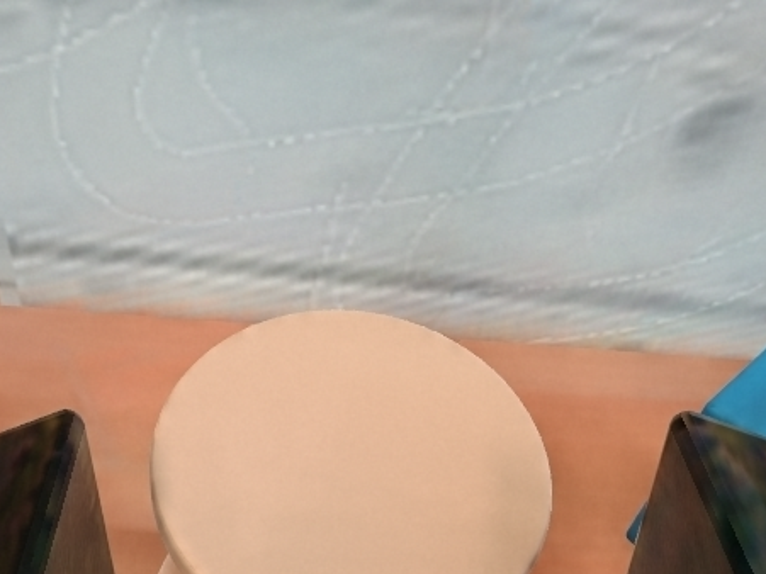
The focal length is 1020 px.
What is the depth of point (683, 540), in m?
0.09
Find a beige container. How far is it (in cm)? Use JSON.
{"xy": [296, 488], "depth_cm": 10.0}
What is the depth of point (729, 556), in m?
0.08
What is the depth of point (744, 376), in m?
0.14
